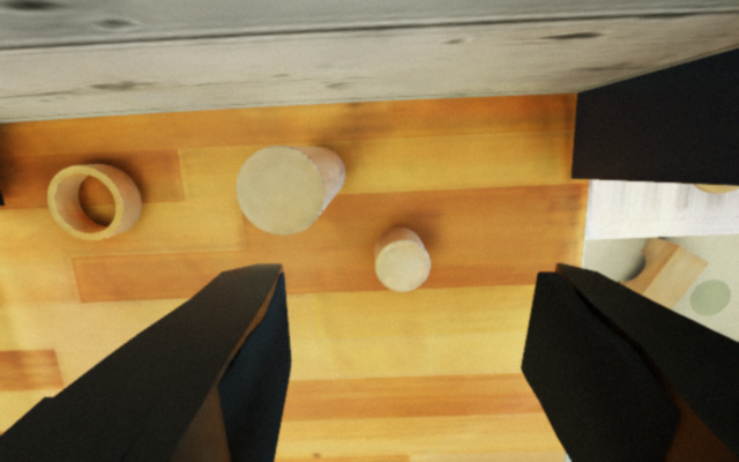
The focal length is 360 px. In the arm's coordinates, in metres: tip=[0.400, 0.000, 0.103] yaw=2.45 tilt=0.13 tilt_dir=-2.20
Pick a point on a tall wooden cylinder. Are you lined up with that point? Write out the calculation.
Tall wooden cylinder: pixel (288, 173)
Where the gripper would land: (385, 206)
Offset right in the picture: about -0.035 m
Offset up in the picture: about 0.025 m
Picture right, in the arm's axes = (cos(yaw), sin(yaw)) = (cos(2.45), sin(2.45)) = (-0.770, 0.638)
Picture up, in the arm's axes = (-sin(yaw), cos(yaw)) = (-0.638, -0.770)
Move = offset right * picture right + offset up * picture up = -0.035 * (-0.770, 0.638) + 0.025 * (-0.638, -0.770) = (0.011, -0.042) m
Goal = tip + move = (0.400, 0.000) + (0.011, -0.042) = (0.411, -0.042) m
Length of the move = sqrt(0.011^2 + (-0.042)^2) = 0.043 m
Lined up (within 0.02 m)? 0.043 >= 0.02, so no
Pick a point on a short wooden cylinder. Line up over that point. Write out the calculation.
Short wooden cylinder: pixel (401, 244)
Where the gripper would land: (385, 206)
Offset right in the picture: about 0.006 m
Offset up in the picture: about -0.014 m
Picture right, in the arm's axes = (cos(yaw), sin(yaw)) = (cos(2.45), sin(2.45)) = (-0.770, 0.638)
Picture up, in the arm's axes = (-sin(yaw), cos(yaw)) = (-0.638, -0.770)
Move = offset right * picture right + offset up * picture up = 0.006 * (-0.770, 0.638) + (-0.014) * (-0.638, -0.770) = (0.004, 0.015) m
Goal = tip + move = (0.400, 0.000) + (0.004, 0.015) = (0.404, 0.015) m
Length of the move = sqrt(0.004^2 + 0.015^2) = 0.016 m
Lined up before moving (within 0.02 m)? 0.016 < 0.02, so yes
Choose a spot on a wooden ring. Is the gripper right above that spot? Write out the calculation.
Wooden ring: pixel (62, 203)
Where the gripper would land: (385, 206)
Offset right in the picture: about -0.177 m
Offset up in the picture: about 0.003 m
Picture right, in the arm's axes = (cos(yaw), sin(yaw)) = (cos(2.45), sin(2.45)) = (-0.770, 0.638)
Picture up, in the arm's axes = (-sin(yaw), cos(yaw)) = (-0.638, -0.770)
Move = offset right * picture right + offset up * picture up = -0.177 * (-0.770, 0.638) + 0.003 * (-0.638, -0.770) = (0.134, -0.115) m
Goal = tip + move = (0.400, 0.000) + (0.134, -0.115) = (0.534, -0.115) m
Length of the move = sqrt(0.134^2 + (-0.115)^2) = 0.177 m
Lined up (within 0.02 m)? 0.177 >= 0.02, so no
